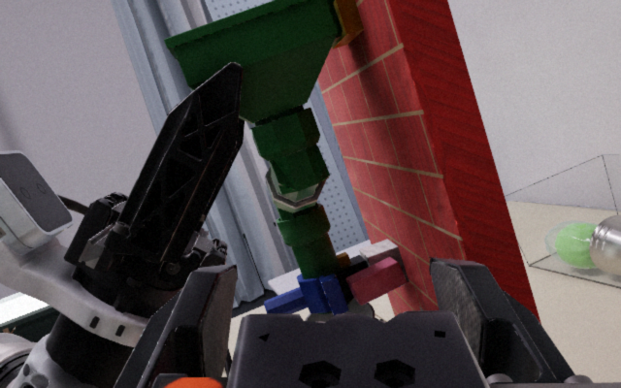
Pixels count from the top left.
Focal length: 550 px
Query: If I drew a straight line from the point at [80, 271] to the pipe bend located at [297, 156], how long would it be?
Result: 4.1 inches.
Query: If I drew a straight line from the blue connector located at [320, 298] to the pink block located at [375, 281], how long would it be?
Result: 1.3 inches.
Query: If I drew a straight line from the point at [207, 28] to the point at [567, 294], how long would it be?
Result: 22.0 inches.
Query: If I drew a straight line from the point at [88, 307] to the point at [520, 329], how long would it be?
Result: 6.7 inches.
